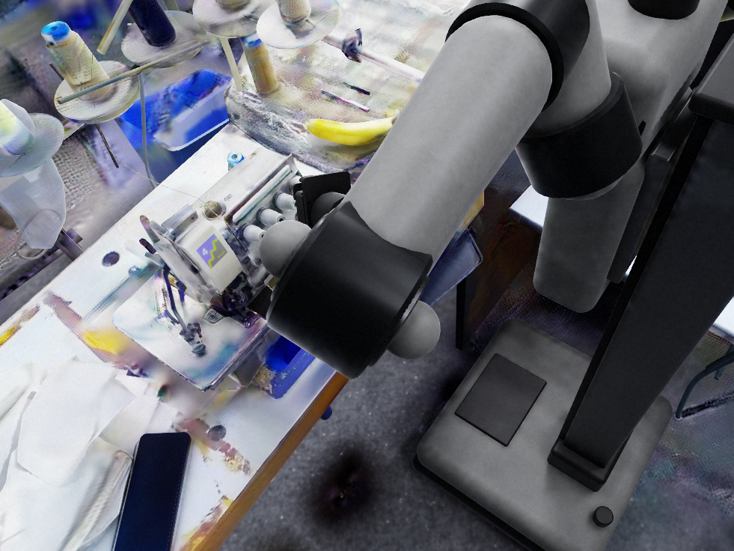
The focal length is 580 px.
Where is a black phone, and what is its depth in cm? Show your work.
Position in the image: (149, 507)
Edge pixels: (127, 490), (179, 501)
Span in the image = √((179 − 127)² + (501 − 490)²) = 53 px
True span ≈ 7.7 cm
Depth = focal length × true span ÷ span in the image = 580 × 7.7 ÷ 53 = 84.3 cm
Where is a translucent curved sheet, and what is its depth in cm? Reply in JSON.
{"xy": [26, 201], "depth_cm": 86.9}
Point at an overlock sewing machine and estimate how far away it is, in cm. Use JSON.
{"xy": [220, 274], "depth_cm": 76.8}
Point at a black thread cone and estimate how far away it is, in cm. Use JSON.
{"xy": [163, 31], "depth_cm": 95.0}
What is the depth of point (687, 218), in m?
0.610
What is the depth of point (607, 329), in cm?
86.7
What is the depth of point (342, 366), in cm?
31.9
